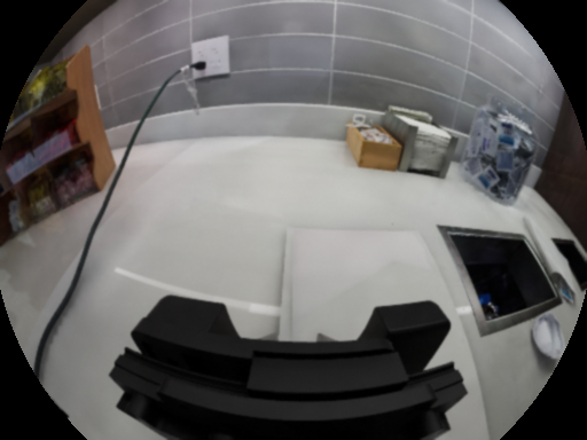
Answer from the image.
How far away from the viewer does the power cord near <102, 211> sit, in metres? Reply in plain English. The photo places the power cord near <102, 211> at a depth of 0.220 m.
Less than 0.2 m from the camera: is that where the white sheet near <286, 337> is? Yes
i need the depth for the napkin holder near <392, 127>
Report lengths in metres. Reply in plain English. The camera is separated from the napkin holder near <392, 127> by 0.433 m.
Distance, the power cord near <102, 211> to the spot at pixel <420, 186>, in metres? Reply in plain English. The distance of the power cord near <102, 211> from the spot at pixel <420, 186> is about 0.576 m.
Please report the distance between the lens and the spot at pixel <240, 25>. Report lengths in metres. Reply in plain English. The z-distance from the camera to the spot at pixel <240, 25> is 0.371 m.
